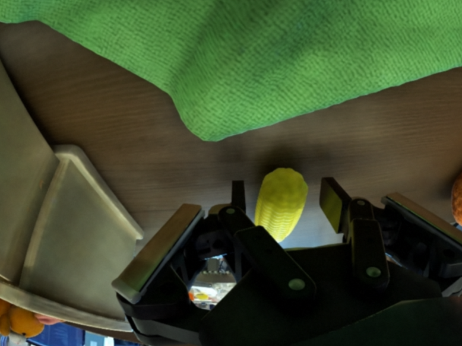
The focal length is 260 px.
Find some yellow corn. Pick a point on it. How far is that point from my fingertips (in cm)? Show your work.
Where the fingertips would meet: at (282, 190), depth ≈ 17.0 cm
Yellow corn: at (281, 215), depth ≈ 15.7 cm
Ahead = object depth - fingertip depth = 15.7 - 17.0 = -1.3 cm
Right of the fingertips ≈ -0.2 cm
Down from the fingertips ≈ 1.4 cm
Straight-line distance = sqrt(ahead^2 + right^2 + down^2) = sqrt((-1.3)^2 + (-0.2)^2 + 1.4^2) = 1.9 cm
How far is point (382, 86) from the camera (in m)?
0.105
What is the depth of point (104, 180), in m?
0.182
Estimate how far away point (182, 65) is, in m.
0.108
